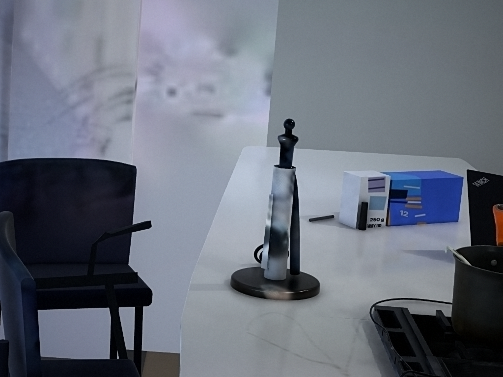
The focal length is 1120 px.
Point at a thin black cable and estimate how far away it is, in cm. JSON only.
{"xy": [414, 371], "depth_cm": 151.7}
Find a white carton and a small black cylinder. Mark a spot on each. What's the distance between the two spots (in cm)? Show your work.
White carton: pixel (373, 183), depth: about 269.3 cm
Small black cylinder: pixel (363, 208), depth: about 267.2 cm
Gap across the image: about 6.6 cm
Depth gap = 269.3 - 267.2 = 2.1 cm
Straight-line distance = sqrt(gap across the image^2 + depth gap^2) = sqrt(6.6^2 + 2.1^2) = 6.9 cm
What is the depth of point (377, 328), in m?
1.915
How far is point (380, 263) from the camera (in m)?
2.385
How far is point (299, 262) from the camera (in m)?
2.155
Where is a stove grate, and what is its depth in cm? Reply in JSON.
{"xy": [439, 317], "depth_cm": 194.4}
